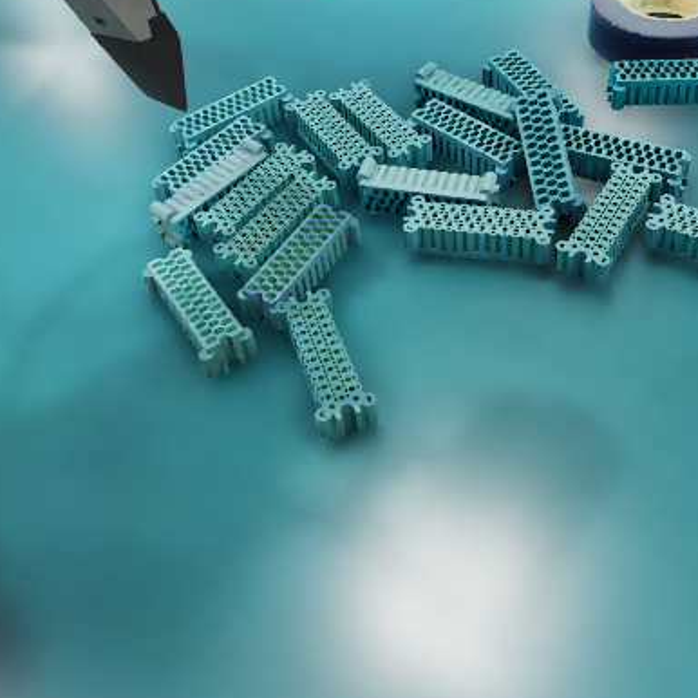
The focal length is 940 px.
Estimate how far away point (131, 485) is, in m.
0.281
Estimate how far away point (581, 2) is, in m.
0.440
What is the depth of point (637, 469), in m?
0.269
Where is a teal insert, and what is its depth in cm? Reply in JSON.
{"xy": [288, 268], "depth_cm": 32.0}
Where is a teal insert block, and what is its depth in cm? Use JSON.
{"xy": [324, 351], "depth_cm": 29.5}
